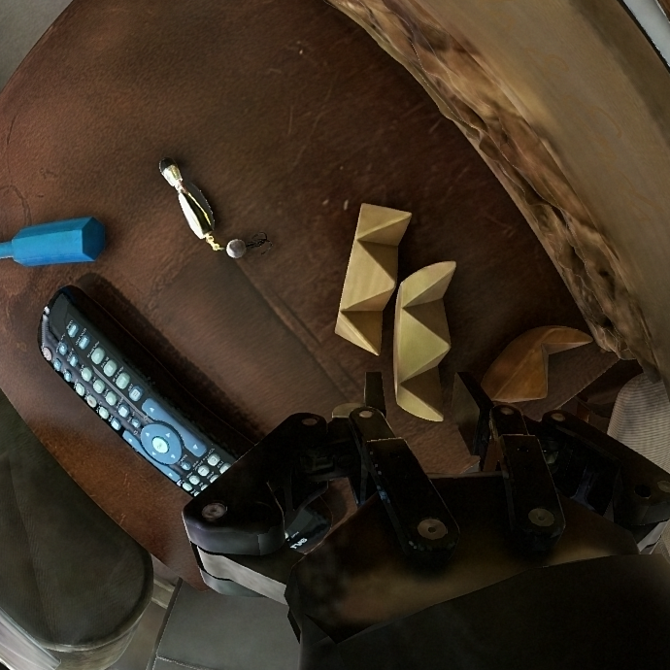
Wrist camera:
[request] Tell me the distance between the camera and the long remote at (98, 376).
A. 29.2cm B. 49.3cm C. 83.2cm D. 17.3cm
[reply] D
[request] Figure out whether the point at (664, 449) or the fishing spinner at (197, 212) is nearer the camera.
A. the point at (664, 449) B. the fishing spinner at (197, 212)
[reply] B
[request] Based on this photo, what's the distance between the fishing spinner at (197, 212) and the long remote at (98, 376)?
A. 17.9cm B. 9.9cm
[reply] B
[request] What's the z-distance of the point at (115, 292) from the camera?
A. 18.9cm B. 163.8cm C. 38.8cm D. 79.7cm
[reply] A
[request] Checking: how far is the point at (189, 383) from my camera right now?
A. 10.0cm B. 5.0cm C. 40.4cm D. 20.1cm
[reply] D
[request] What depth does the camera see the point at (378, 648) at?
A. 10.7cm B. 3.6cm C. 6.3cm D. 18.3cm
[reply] B
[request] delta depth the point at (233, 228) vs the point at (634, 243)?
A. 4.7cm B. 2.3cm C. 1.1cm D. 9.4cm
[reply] D
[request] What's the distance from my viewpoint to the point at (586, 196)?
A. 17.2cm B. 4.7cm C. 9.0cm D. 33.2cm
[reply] C
